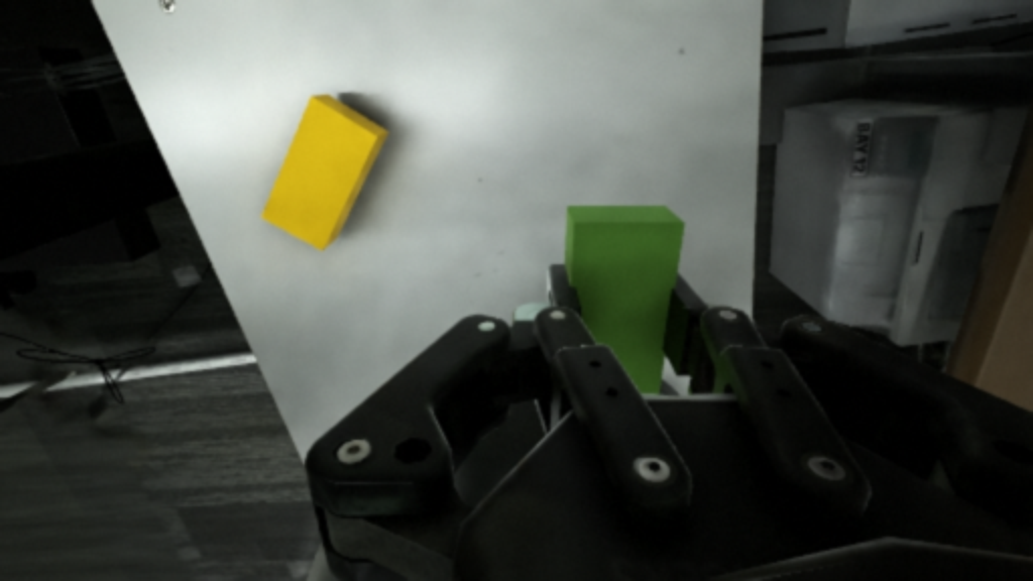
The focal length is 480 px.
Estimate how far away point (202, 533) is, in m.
1.57
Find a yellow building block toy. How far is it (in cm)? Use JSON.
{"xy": [313, 164], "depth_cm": 22.0}
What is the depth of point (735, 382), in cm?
9.5
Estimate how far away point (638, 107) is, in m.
0.23
